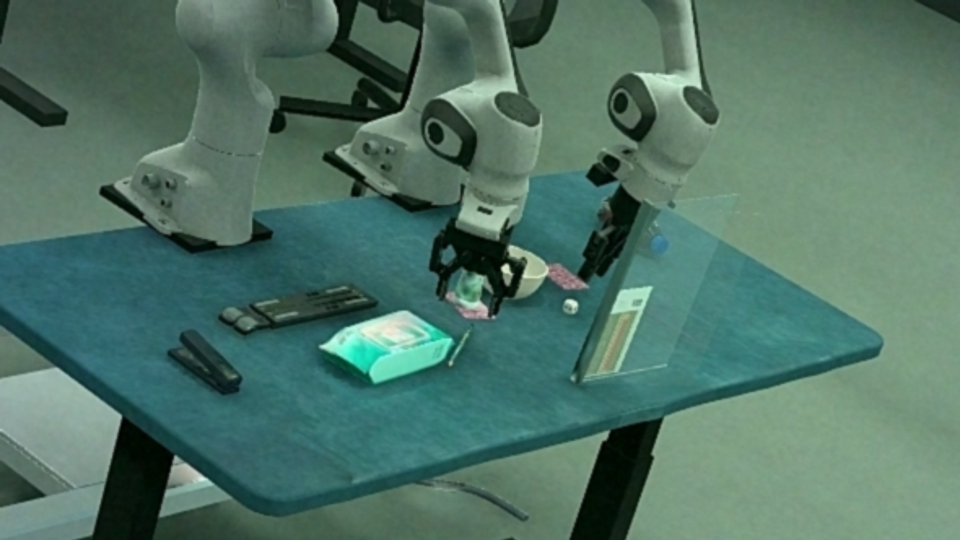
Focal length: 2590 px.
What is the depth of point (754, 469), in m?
5.462
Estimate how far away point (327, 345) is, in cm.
360.3
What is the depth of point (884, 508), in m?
5.483
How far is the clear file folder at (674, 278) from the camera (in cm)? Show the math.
Actual span ≈ 30.5 cm
Edges: (631, 383), (708, 196)
Span in the image = √((708 - 631)² + (383 - 196)²) = 202 px
Distance = focal length × actual span / span in the image = 2590 × 30.5 / 202 = 391.1 cm
